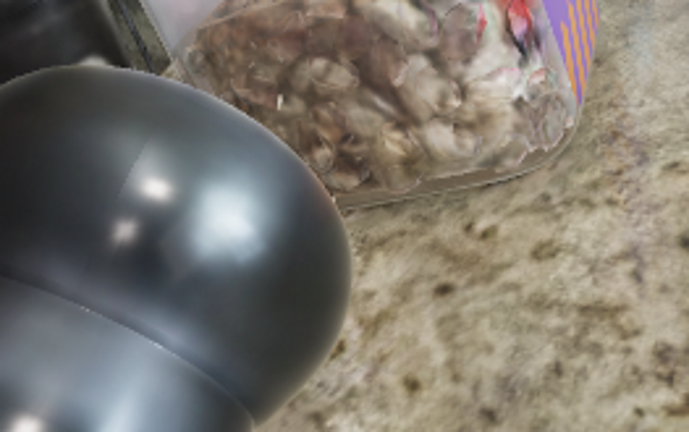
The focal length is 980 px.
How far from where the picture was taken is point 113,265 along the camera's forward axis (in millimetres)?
98

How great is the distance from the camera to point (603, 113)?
0.993 feet

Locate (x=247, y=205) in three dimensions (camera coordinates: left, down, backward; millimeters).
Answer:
(10, -1, -102)

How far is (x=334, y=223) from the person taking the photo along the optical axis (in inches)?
4.45

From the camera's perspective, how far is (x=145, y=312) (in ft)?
0.32

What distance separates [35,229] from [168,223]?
1.3 cm

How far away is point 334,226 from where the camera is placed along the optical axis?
0.370 ft

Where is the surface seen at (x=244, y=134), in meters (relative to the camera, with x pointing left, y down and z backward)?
(0.011, -0.009, -0.106)

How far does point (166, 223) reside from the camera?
0.10 metres

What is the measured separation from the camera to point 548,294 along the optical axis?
9.43 inches

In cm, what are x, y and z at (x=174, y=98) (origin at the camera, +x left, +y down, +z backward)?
(1.8, -1.3, -10.5)

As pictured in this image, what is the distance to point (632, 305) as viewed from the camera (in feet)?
0.73

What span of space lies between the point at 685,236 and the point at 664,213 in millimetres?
13

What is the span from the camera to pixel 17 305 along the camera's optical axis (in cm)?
9.7
